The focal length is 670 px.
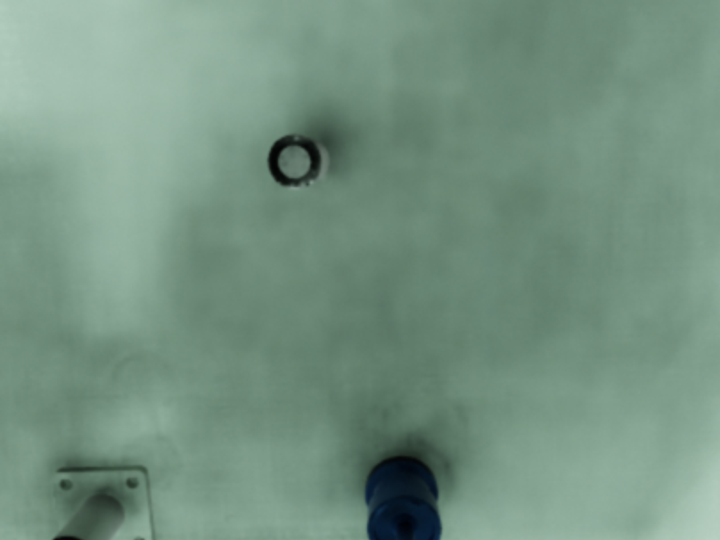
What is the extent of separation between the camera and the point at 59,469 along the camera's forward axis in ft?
0.413

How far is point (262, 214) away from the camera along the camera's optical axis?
0.118 meters

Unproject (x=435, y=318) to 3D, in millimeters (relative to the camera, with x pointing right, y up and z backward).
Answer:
(14, -9, -120)

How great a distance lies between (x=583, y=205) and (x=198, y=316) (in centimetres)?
7.1

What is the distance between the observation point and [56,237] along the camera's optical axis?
0.390ft

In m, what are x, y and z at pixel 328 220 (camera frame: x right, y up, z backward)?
(-0.005, 0.009, -0.117)

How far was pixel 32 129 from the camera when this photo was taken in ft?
0.380

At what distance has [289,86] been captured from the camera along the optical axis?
11.4 centimetres

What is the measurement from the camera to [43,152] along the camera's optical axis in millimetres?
116

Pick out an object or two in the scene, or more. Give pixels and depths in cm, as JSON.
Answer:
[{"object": "small blue cylinder", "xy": [410, 535], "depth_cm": 10.8}]

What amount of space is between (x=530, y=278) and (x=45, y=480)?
0.321 feet

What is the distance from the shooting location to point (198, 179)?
0.383ft

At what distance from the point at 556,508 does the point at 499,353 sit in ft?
0.109

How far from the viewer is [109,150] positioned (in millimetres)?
116
